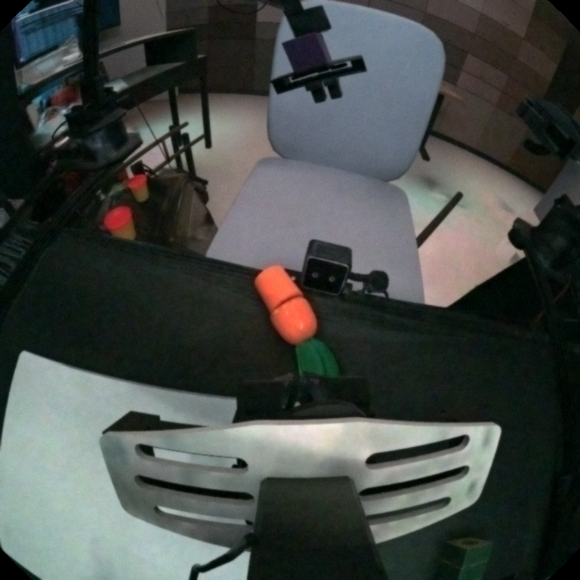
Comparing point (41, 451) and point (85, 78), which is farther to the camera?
point (85, 78)

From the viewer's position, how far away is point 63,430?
0.568 ft

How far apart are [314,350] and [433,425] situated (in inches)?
6.50

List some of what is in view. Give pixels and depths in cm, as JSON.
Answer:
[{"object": "toy carrot", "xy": [288, 321], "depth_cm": 23.6}, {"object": "dark green block", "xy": [452, 545], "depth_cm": 13.7}, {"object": "dough tub", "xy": [135, 182], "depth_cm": 54.2}]

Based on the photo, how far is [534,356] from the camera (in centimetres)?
27.3

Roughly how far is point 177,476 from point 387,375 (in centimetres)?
23.0

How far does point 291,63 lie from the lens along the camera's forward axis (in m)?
0.241

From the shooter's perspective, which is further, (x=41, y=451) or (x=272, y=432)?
(x=41, y=451)

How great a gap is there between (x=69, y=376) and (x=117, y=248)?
0.179 meters

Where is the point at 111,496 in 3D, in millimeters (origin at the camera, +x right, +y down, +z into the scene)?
(-161, 186, 151)

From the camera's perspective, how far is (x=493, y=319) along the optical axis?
0.994 feet

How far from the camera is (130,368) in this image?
22.7cm

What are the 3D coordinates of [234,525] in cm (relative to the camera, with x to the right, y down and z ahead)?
(-2.1, 8.7, 7.1)

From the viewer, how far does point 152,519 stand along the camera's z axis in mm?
68

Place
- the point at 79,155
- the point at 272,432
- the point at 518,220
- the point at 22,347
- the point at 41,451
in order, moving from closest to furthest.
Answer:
the point at 272,432 → the point at 41,451 → the point at 22,347 → the point at 79,155 → the point at 518,220

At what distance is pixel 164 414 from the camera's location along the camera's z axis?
20.4cm

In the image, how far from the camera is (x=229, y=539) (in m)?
0.068

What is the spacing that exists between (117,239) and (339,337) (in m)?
0.319
